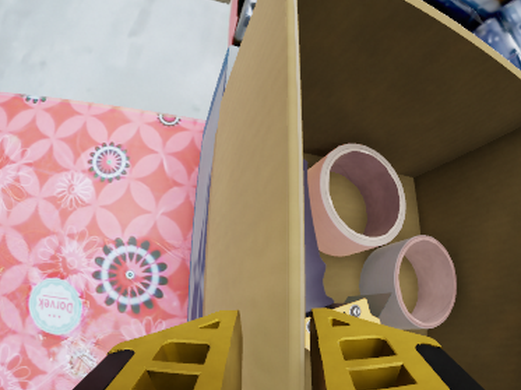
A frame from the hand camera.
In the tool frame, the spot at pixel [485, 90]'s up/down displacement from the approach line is 5 cm up.
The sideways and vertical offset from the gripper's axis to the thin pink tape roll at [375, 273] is 9 cm to the right and 11 cm down.
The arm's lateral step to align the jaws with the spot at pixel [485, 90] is 16 cm to the right.
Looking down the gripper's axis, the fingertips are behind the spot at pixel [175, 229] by 33 cm.
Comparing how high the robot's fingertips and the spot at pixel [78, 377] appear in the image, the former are higher.
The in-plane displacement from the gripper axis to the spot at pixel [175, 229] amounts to 14 cm to the left and 17 cm down.
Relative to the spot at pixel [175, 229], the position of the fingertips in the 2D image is lower.
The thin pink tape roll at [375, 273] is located 21 cm from the end effector's fingertips.
